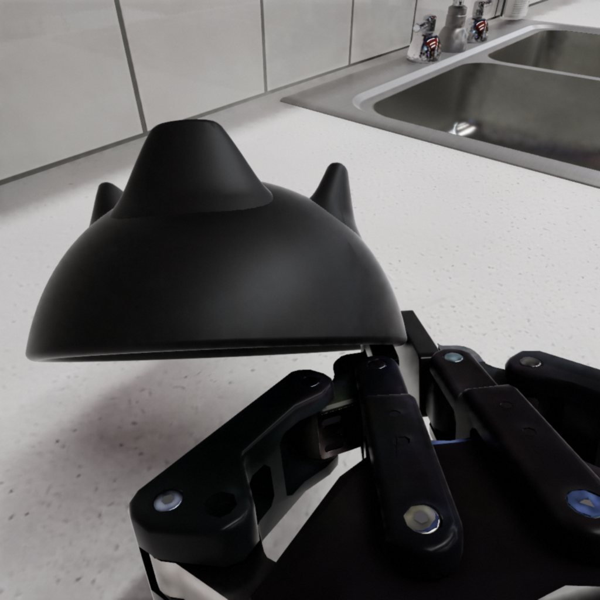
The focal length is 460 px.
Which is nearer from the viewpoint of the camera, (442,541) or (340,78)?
(442,541)

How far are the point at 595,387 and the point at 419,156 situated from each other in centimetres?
42.0

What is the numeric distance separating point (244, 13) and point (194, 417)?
52.6 cm

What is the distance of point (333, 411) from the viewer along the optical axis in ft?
0.387

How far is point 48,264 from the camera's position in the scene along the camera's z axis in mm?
336

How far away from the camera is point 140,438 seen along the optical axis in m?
0.224

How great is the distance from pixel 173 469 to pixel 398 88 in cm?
70.9

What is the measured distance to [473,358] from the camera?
0.123 metres

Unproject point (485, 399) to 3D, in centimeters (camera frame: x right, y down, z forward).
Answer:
(3.9, 2.1, 9.8)

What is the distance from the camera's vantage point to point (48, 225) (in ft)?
1.240

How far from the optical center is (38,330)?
11.9 cm

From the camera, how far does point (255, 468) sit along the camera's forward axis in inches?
3.91

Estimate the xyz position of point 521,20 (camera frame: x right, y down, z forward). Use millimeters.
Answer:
(517, -651, 1073)

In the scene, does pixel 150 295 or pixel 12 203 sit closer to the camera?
pixel 150 295

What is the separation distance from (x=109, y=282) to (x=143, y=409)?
5.77 inches

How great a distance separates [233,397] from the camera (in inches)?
9.58

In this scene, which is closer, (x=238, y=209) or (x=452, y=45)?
(x=238, y=209)
